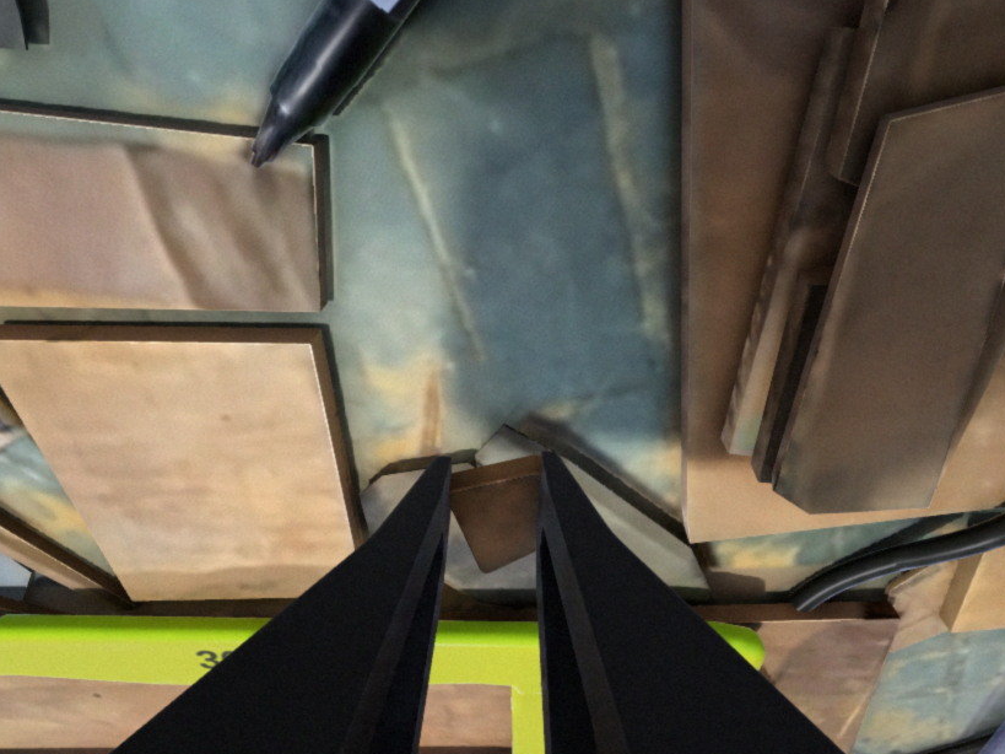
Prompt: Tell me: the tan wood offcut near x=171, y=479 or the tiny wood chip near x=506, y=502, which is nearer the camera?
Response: tiny wood chip

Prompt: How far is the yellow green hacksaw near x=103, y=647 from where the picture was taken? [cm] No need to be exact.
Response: 17

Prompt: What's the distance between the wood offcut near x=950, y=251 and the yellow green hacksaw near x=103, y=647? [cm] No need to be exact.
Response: 25

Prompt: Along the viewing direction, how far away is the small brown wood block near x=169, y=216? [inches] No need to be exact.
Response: 5

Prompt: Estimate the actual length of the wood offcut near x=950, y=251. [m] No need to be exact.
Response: 0.09

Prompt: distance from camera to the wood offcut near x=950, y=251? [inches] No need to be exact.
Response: 4

